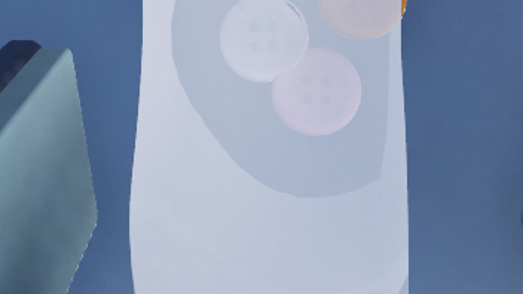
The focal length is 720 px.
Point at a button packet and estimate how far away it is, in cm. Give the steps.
Pixel: (275, 227)
Opposite edges: (132, 169), (407, 169)
Apparent span = 407 - 132 = 275 px
Actual span ≈ 4.3 cm
Distance from the camera = focal length * actual span / apparent span = 720 * 4.3 / 275 = 11.3 cm
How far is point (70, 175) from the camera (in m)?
0.07
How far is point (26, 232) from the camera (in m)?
0.06
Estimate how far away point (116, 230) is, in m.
0.12
